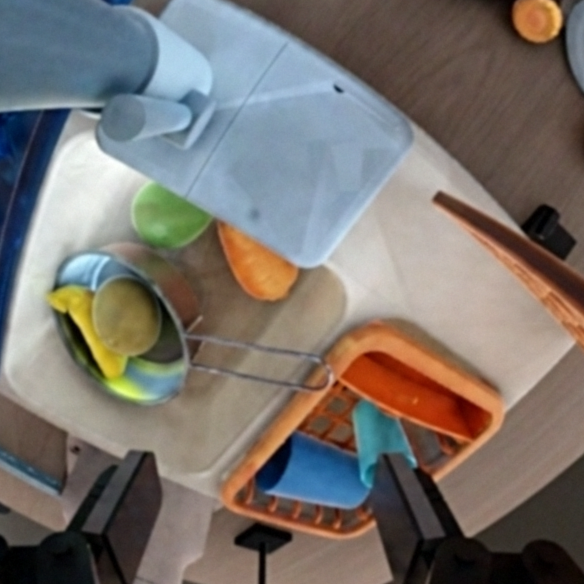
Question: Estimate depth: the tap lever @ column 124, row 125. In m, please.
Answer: 0.051 metres

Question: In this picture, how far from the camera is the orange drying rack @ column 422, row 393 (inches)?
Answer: 8.0 inches

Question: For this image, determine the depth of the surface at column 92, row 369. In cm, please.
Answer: 21.2 centimetres

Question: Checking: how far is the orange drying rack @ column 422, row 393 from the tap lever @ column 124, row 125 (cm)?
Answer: 20.2 centimetres

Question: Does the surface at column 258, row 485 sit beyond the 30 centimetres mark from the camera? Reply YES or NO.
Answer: NO

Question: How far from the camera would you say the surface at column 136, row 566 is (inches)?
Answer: 2.8 inches

